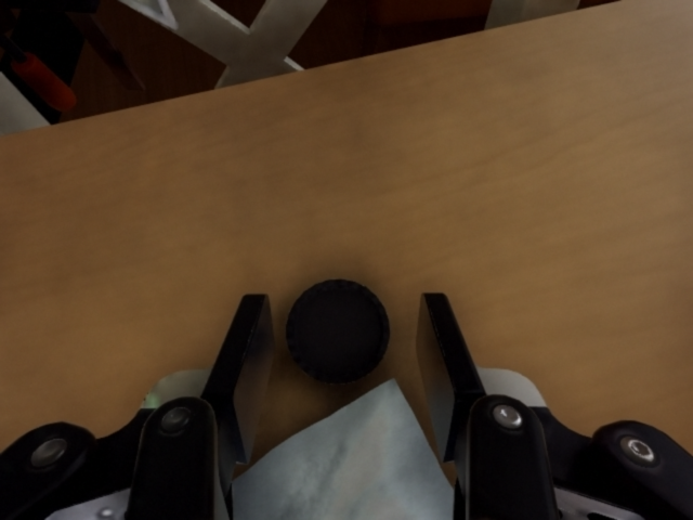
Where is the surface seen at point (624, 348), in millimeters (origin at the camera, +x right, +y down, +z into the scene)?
(90, 29, 125)

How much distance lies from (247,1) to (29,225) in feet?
4.203

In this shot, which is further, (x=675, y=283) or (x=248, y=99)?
(x=248, y=99)

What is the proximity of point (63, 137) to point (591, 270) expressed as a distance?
0.666 ft

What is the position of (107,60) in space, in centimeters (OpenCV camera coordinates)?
(-20.2, -16.9, 32.7)

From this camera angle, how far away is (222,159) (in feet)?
0.484

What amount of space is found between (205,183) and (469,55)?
4.70 inches

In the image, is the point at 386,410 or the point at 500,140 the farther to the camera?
the point at 500,140

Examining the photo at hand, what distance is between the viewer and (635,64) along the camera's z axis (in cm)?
15.8

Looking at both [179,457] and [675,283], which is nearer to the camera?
[179,457]

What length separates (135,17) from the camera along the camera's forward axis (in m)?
1.142

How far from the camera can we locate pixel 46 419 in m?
0.121

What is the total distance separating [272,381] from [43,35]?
2.756ft

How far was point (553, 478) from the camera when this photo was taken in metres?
0.063

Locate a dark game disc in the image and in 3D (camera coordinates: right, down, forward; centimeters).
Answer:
[329,343], at (-0.5, 2.6, 12.2)

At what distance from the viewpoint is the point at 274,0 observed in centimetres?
21.1

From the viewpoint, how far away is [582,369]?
123 mm

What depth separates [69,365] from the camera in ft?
0.412
